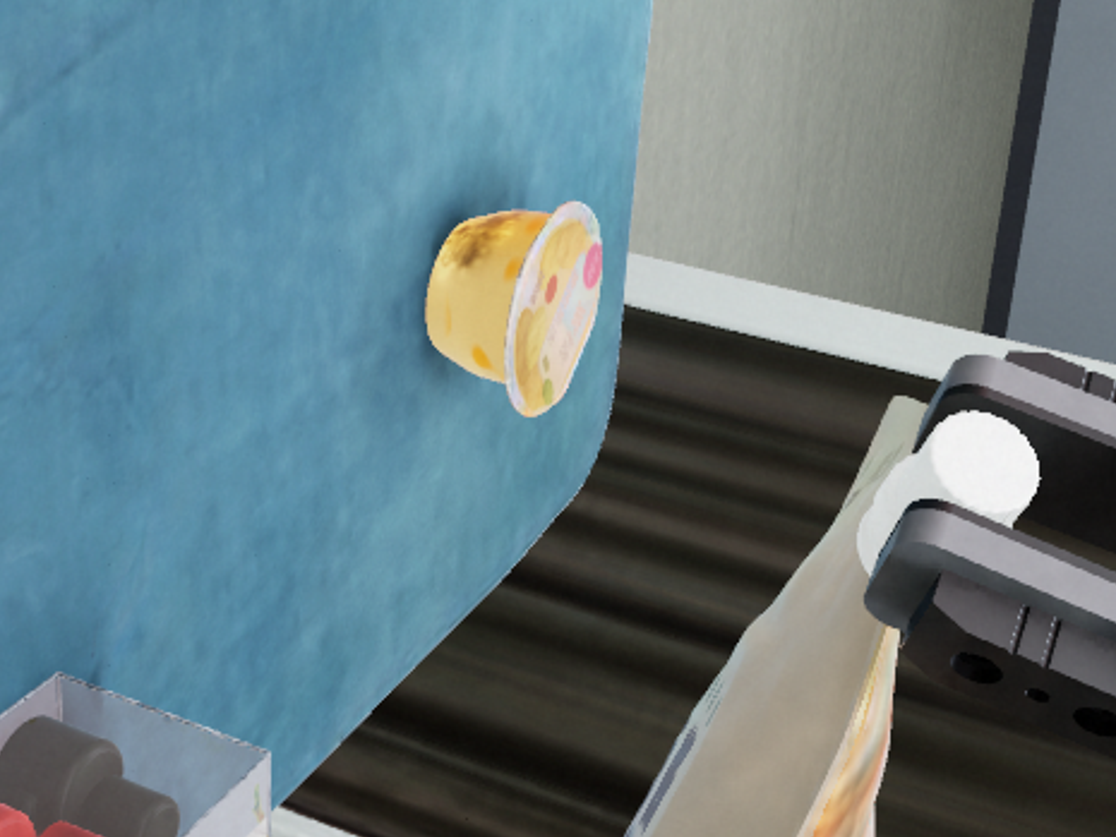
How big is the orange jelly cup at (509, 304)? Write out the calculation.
True span ~ 7.2 cm
Opposite edges: (480, 376), (547, 213)
Apparent span = sqrt((547 - 480)**2 + (376 - 213)**2) = 176 px
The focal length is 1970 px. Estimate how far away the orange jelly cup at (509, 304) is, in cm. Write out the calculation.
Depth = focal length * true span / apparent span = 1970 * 7.2 / 176 = 80.6 cm
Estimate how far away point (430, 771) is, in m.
1.395
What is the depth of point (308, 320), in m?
0.714
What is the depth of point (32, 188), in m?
0.550
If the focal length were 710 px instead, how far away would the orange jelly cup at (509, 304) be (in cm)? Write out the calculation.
Depth = focal length * true span / apparent span = 710 * 7.2 / 176 = 29.0 cm
